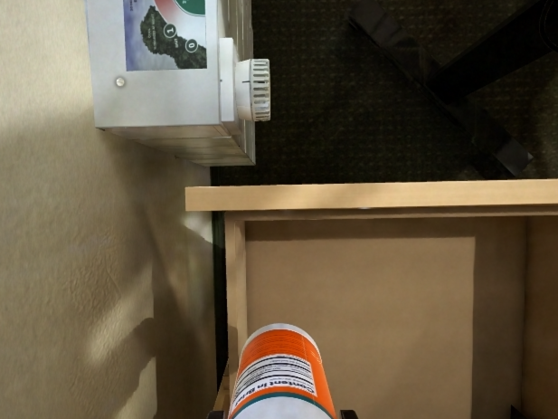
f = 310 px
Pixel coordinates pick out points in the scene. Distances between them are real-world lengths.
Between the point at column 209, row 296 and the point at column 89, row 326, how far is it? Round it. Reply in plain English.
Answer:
Around 48 centimeters.
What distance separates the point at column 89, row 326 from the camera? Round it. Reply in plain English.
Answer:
Around 27 centimeters.
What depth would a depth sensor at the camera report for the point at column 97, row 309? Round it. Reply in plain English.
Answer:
It's about 29 centimeters away.
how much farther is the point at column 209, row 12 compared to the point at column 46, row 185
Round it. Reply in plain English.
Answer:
That's about 6 centimeters.
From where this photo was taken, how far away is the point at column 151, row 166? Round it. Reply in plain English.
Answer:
Estimated at 42 centimeters.
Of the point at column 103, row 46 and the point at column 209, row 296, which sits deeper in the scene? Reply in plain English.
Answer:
The point at column 209, row 296 is further.
